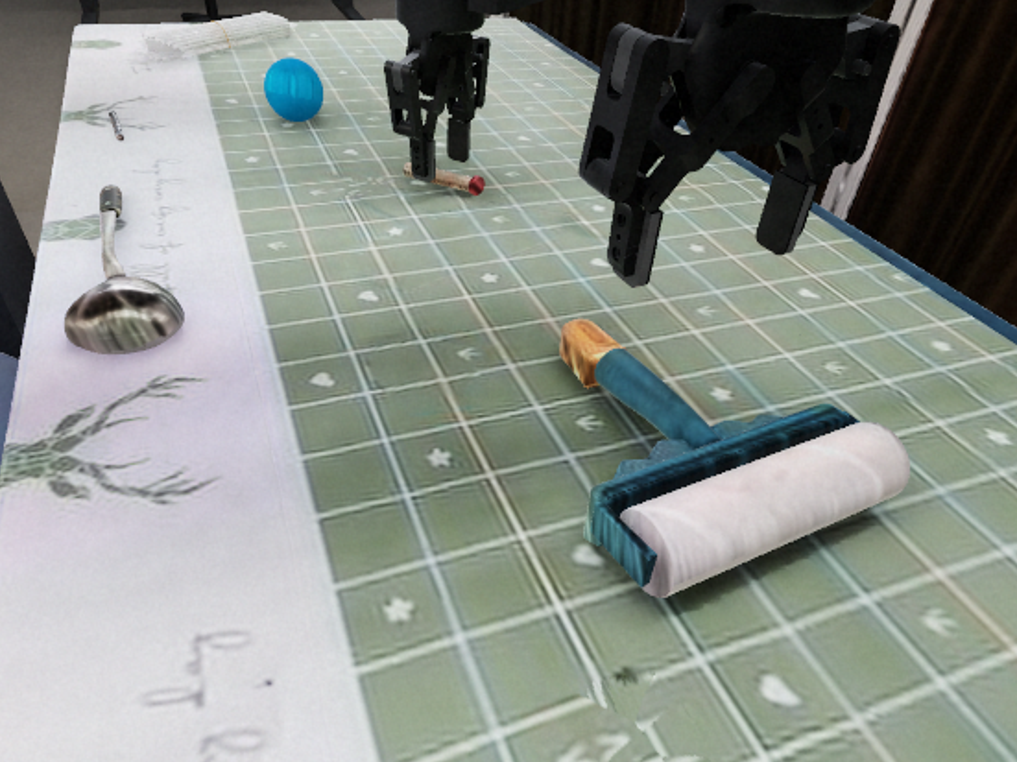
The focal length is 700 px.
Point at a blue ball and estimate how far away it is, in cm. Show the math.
Position in the image: (294, 95)
Edge pixels: (264, 89), (323, 89)
Apparent size = 323 - 264 = 59 px
Real size: about 6.2 cm
Distance from the camera = focal length * real size / apparent size = 700 * 6.2 / 59 = 73.6 cm
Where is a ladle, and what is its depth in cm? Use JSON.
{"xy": [117, 320], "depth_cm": 45.6}
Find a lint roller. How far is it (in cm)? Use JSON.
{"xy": [661, 517], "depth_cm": 32.1}
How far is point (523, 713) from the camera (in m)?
0.30
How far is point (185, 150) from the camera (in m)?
0.72
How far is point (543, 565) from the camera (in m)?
0.36
